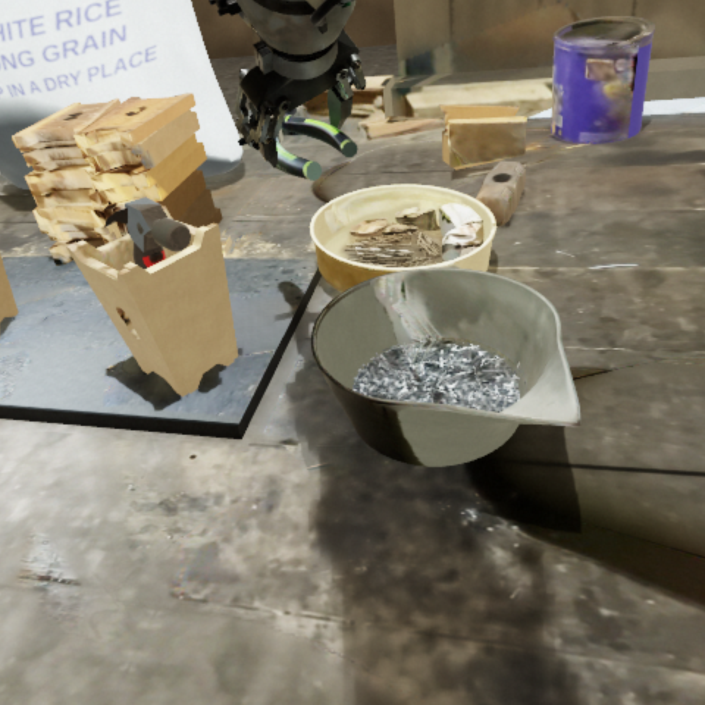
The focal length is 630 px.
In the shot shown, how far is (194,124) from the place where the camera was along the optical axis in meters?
0.972

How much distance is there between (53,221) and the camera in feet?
3.108

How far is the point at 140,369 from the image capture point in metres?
0.724

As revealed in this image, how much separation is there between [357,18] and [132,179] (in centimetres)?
153.8

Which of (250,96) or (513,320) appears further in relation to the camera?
(513,320)

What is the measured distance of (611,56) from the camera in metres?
1.075

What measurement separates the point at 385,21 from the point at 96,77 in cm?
133.3

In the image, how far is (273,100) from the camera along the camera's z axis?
18.43 inches

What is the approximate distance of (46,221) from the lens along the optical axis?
0.945 meters

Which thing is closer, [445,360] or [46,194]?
[445,360]

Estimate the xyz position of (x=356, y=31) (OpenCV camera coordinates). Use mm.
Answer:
(13, -1078, 2101)

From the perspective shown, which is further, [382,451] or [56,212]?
[56,212]

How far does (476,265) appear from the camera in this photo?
0.788m

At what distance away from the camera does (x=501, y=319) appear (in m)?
0.651

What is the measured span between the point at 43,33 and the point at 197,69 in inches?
11.33

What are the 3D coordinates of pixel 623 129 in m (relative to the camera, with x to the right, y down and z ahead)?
(0.506, -0.415, 1.163)

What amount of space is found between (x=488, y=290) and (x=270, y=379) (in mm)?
260
